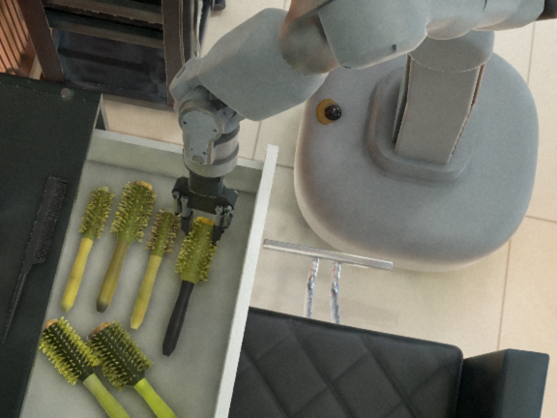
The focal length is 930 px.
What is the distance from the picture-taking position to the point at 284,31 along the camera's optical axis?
935 mm

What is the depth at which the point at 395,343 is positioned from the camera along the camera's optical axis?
172.1cm

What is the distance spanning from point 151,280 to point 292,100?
0.488 m

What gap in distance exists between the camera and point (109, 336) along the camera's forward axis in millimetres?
1351

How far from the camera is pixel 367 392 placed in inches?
66.36

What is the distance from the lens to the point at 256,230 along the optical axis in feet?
4.254

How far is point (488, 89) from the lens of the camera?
221.0 centimetres

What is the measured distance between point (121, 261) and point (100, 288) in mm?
51

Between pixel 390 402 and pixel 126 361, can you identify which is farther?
pixel 390 402

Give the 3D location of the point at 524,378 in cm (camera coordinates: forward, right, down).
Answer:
(149.6, 39.1, 27.0)

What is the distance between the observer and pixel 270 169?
132.4 centimetres

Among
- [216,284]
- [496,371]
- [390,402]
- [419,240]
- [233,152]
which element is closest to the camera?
[233,152]

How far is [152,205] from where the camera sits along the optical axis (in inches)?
56.22

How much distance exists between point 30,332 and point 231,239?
1.203 ft

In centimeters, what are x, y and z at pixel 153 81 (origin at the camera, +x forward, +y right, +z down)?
(237.0, -31.9, -32.4)

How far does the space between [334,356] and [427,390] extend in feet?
0.591

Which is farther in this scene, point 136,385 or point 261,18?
point 136,385
